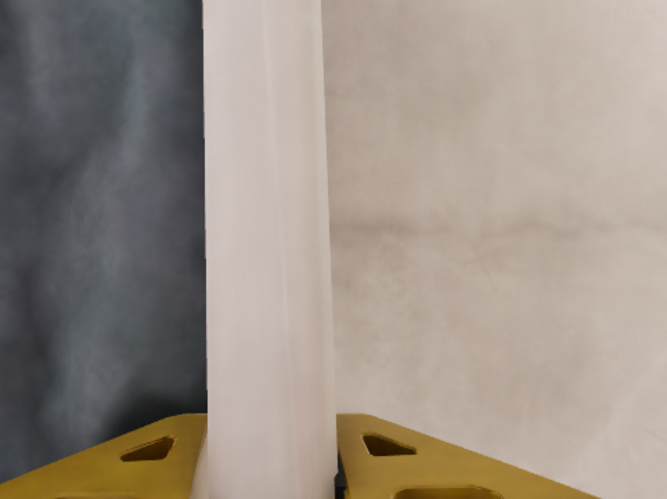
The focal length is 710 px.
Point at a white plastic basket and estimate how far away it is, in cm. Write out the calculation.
Pixel: (266, 154)
Edge pixels: (206, 220), (329, 219)
Size in the image = √((329 − 206)² + (220 − 219)²) = 123 px
Actual size ≈ 1.3 cm
Depth = focal length × actual size ÷ size in the image = 710 × 1.3 ÷ 123 = 7.5 cm
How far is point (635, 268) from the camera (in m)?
0.189
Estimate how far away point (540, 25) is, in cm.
19.3
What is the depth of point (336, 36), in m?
0.208
